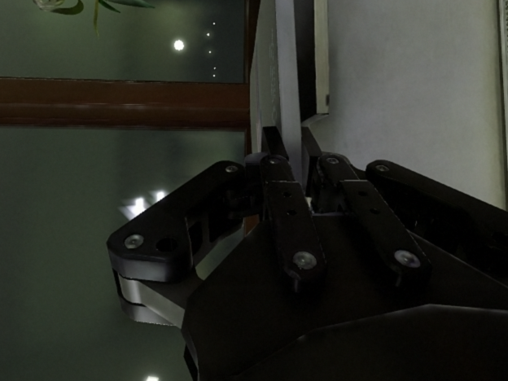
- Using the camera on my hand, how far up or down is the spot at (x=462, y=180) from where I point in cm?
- 8.0 cm down.
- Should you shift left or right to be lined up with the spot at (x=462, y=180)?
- Right.
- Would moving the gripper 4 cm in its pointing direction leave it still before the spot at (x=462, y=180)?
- Yes.
